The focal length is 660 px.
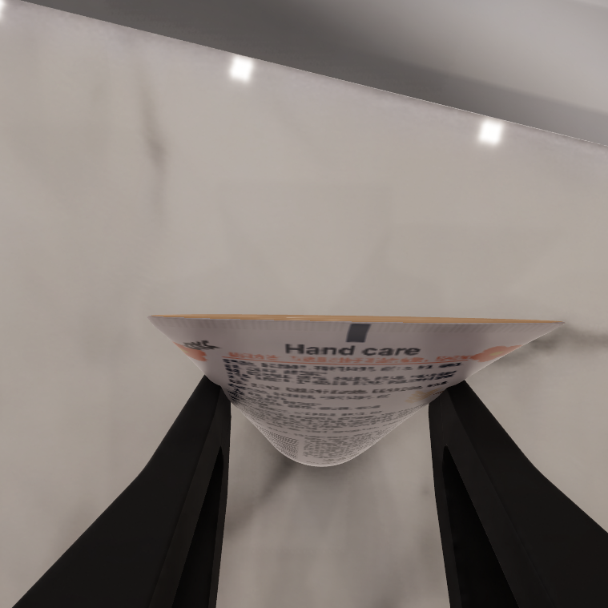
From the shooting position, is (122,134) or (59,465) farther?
(122,134)

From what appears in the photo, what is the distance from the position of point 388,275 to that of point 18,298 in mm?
115

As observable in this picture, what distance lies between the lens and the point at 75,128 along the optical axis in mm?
221

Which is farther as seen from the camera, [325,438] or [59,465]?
[59,465]

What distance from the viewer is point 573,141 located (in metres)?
0.225

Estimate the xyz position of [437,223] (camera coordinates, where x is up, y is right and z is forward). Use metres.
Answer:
(0.026, 0.043, 0.215)

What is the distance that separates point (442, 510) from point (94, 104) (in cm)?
17.4

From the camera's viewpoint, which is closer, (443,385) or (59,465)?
(443,385)

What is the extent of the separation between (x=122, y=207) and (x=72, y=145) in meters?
0.028

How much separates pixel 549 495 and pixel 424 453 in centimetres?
10.7

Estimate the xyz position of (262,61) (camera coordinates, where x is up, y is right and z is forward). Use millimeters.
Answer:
(84, -14, 230)

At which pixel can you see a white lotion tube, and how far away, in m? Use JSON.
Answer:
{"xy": [353, 396], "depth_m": 0.114}

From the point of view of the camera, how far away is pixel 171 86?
22.6cm

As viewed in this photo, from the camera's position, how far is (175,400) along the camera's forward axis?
0.647 ft

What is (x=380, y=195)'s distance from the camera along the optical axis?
21.7cm

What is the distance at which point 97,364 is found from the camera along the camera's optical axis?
0.199 m

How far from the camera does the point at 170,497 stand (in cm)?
9.0

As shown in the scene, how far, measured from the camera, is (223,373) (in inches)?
4.29
